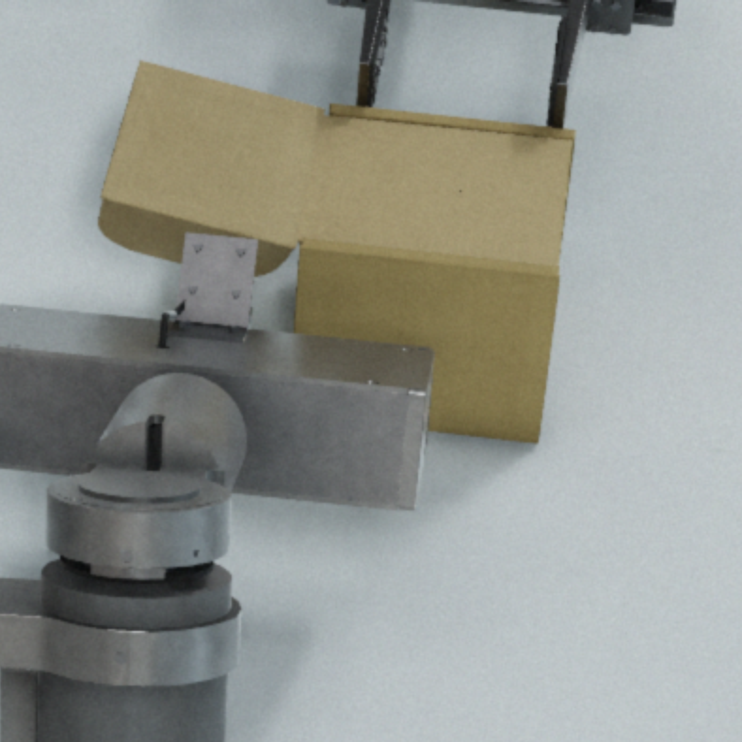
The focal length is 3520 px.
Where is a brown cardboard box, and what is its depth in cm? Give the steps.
Position in the image: (475, 272)
Endpoints: (100, 216), (558, 289)
Apparent span = sqrt((558 - 100)^2 + (289 - 216)^2) = 464 px
True span ≈ 17.9 cm
Distance = focal length * true span / apparent span = 3520 * 17.9 / 464 = 135.8 cm
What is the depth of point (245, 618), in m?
1.309
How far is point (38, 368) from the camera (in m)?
1.233
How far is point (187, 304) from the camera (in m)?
1.294
